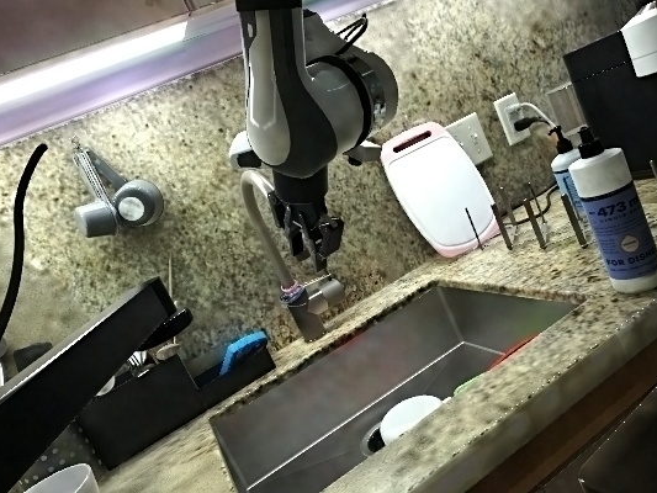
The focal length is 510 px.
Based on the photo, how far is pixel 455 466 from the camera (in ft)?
1.637

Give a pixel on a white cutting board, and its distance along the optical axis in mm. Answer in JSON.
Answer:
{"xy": [433, 184], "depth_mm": 1125}

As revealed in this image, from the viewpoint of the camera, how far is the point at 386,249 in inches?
44.79

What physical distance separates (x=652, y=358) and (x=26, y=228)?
0.985 meters

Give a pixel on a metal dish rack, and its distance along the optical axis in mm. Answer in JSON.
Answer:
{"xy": [578, 229], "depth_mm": 828}

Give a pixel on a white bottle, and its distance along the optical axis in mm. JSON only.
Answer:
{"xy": [619, 195], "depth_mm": 602}

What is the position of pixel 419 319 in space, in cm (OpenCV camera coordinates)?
(18.4, 14.8, 102.4)

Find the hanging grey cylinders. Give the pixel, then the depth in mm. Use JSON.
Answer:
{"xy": [137, 200], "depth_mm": 887}

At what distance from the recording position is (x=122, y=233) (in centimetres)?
94.6

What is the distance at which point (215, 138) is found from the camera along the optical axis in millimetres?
1004

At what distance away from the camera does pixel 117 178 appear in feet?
3.054

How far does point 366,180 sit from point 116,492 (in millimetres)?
744

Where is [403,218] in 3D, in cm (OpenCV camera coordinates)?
(17.0, -6.3, 115.3)

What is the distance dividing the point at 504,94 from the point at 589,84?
22.6 cm

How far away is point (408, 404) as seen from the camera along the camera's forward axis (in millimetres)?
759

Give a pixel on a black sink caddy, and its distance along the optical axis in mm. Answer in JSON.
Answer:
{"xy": [165, 402], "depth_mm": 885}

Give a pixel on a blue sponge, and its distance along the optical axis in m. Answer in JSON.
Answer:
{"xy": [237, 350], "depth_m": 0.911}

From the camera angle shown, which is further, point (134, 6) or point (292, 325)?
point (292, 325)

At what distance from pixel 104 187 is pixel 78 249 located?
12.4cm

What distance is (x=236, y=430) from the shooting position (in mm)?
895

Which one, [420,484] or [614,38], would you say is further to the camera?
[614,38]

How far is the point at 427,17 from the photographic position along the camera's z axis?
3.843 ft

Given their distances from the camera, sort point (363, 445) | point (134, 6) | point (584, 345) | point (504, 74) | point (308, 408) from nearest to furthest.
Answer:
point (584, 345) < point (134, 6) < point (363, 445) < point (308, 408) < point (504, 74)
